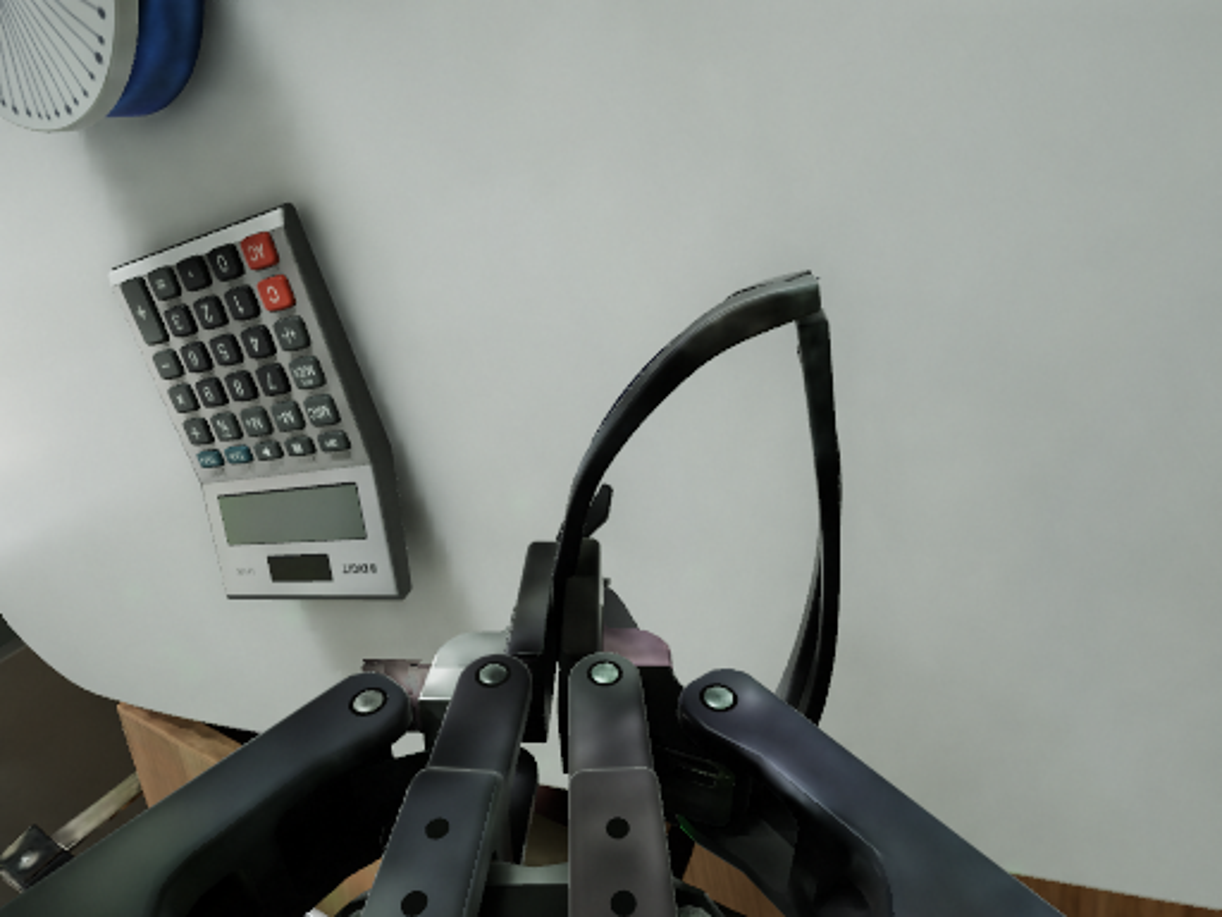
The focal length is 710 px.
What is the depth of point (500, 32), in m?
0.19
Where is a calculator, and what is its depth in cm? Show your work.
Pixel: (311, 462)
Edges: (202, 234), (338, 598)
Size in pixels = √((338 − 202)² + (598 − 234)²) = 389 px
Actual size ≈ 14.0 cm
Depth = focal length × actual size ÷ size in pixels = 710 × 14.0 ÷ 389 = 25.6 cm
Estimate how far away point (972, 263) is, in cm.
16.7
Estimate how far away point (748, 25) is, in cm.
16.4
